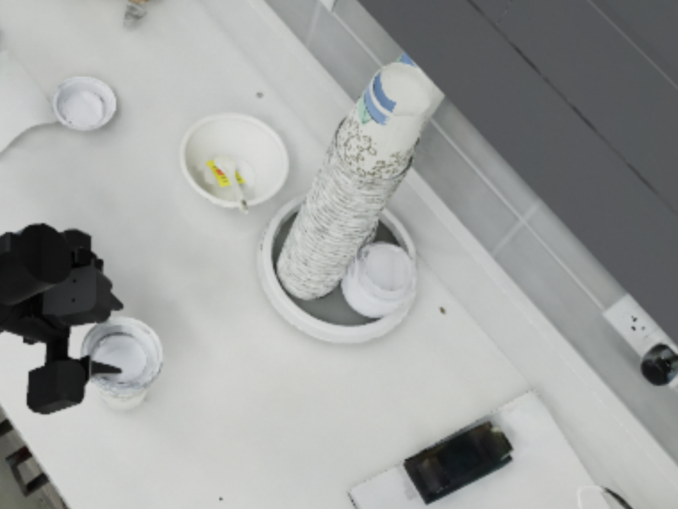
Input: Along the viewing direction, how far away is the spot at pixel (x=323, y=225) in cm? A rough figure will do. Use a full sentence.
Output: The distance between the lens and the spot at pixel (x=323, y=225) is 104 centimeters.
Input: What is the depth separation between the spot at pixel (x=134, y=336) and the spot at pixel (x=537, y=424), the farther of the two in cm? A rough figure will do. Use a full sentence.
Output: The distance from the camera to the spot at pixel (x=537, y=424) exceeds that to the spot at pixel (x=134, y=336) by 18 centimeters.
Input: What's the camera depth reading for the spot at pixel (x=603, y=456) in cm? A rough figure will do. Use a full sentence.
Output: From the lens, the spot at pixel (x=603, y=456) is about 118 centimeters away.
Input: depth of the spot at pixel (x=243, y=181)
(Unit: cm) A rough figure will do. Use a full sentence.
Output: The spot at pixel (x=243, y=181) sits 125 centimeters from the camera.
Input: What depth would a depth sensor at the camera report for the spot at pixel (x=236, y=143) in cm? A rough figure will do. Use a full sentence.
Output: Relative to the camera, the spot at pixel (x=236, y=143) sits at a depth of 128 centimeters.
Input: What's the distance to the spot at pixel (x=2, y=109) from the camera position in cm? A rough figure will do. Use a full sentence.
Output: Seen from the camera, the spot at pixel (x=2, y=109) lies at a depth of 122 centimeters.
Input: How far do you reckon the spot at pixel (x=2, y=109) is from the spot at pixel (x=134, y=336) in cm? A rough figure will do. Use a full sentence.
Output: Measured in 3D, the distance from the spot at pixel (x=2, y=109) to the spot at pixel (x=134, y=336) is 44 centimeters.
